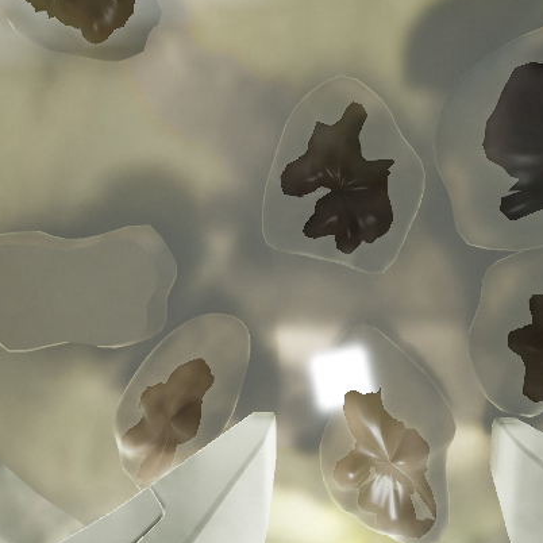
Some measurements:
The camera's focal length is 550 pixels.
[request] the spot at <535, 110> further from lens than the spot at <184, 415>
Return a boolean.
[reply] False
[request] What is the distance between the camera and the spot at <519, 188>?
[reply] About 3.4 in
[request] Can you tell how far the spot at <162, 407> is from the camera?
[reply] About 4.1 in
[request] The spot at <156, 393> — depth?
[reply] About 4.1 in
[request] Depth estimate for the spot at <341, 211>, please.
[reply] About 3.6 in
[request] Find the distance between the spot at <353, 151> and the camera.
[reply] About 3.5 in
